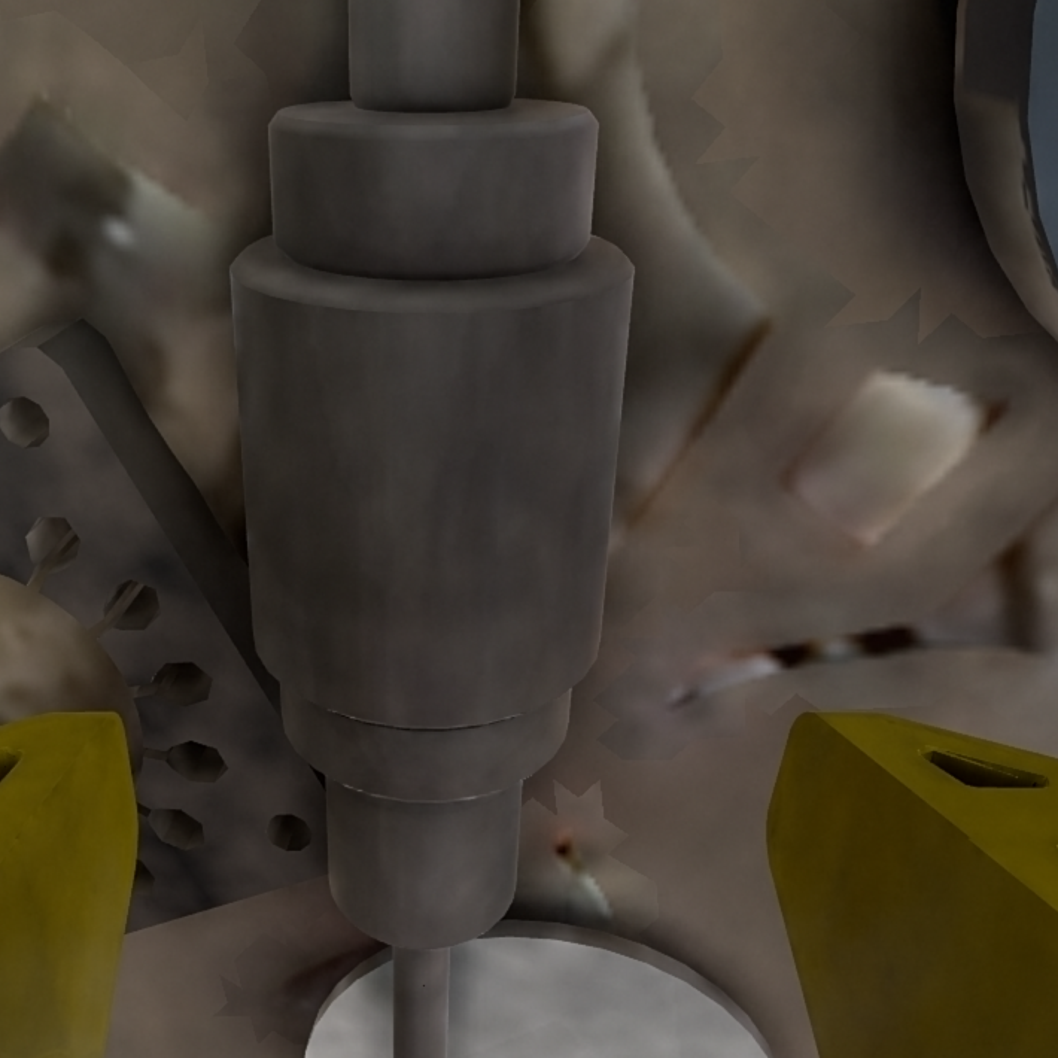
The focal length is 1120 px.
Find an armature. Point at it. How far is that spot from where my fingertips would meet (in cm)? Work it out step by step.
Where the fingertips would meet: pixel (455, 770), depth ≈ 8.4 cm
Armature: pixel (391, 212), depth ≈ 8.5 cm
Forward = object depth − fingertip depth = 8.5 − 8.4 = 0.1 cm
Right of the fingertips ≈ -0.5 cm
Down from the fingertips ≈ -4.2 cm
Straight-line distance = √(forward² + right² + down²) = √(0.1² + (-0.5)² + (-4.2)²) = 4.2 cm
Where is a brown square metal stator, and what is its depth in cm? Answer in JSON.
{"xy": [36, 438], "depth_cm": 11.6}
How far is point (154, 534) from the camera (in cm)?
11.6
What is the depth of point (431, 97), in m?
0.087
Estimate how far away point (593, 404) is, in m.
0.093
